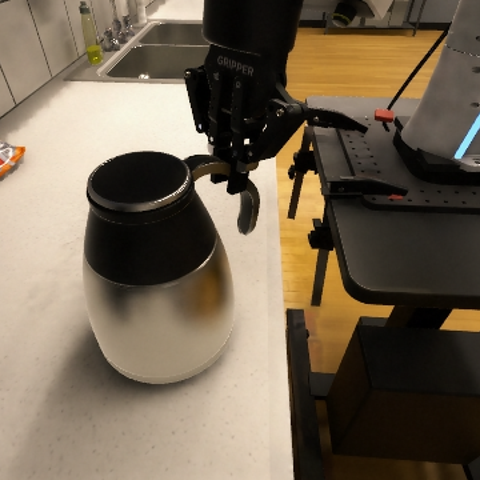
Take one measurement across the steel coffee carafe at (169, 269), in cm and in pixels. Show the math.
Actual size ≈ 12.9 cm
Endpoints: (82, 272), (230, 267)
Apparent size = √((230 - 82)² + (272 - 267)²) = 148 px
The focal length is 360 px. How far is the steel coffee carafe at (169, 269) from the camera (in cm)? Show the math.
Distance = focal length · actual size / apparent size = 360 · 12.9 / 148 = 31.4 cm
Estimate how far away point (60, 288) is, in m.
0.446
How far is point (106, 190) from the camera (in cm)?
26.1
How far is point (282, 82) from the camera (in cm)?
27.9
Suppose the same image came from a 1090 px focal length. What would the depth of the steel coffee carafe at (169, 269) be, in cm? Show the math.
Distance = focal length · actual size / apparent size = 1090 · 12.9 / 148 = 95.0 cm
